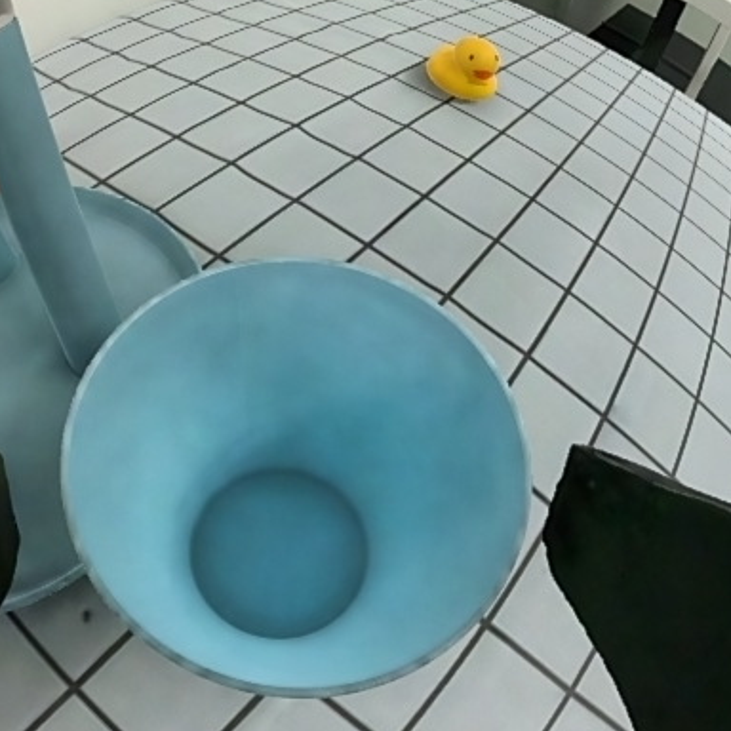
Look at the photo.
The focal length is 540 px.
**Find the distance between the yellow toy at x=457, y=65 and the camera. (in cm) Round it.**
About 29 centimetres

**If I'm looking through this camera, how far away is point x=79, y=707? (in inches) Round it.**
About 4 inches

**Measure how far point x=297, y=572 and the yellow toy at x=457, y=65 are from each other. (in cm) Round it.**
About 29 centimetres

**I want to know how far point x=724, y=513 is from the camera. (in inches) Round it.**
About 2 inches

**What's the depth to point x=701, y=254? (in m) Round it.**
About 0.28 metres

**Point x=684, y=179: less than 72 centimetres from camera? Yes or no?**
Yes

